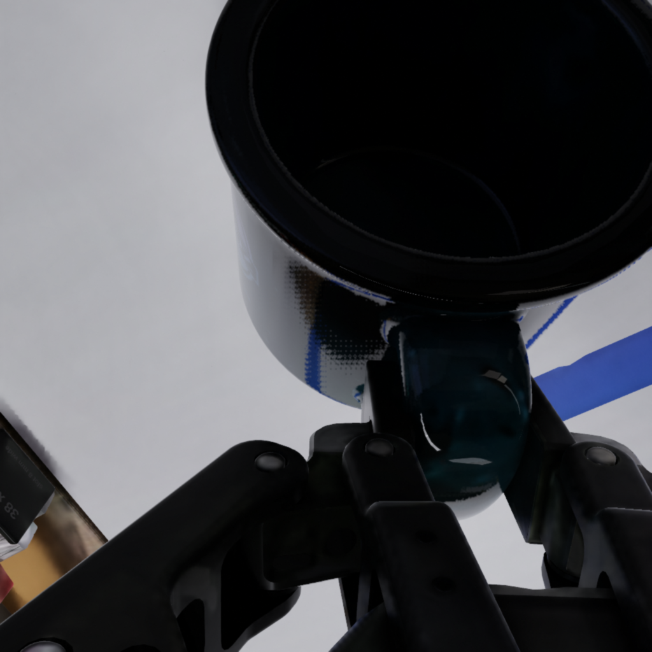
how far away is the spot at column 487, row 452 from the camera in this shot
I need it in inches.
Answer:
About 5.6in
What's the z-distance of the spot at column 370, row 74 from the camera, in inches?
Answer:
About 8.3in
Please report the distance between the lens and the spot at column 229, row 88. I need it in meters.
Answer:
About 0.149m
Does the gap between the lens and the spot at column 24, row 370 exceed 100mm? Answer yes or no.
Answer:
Yes
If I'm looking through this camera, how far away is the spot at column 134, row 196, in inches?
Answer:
About 11.1in
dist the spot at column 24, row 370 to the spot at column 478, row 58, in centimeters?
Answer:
About 22.7cm
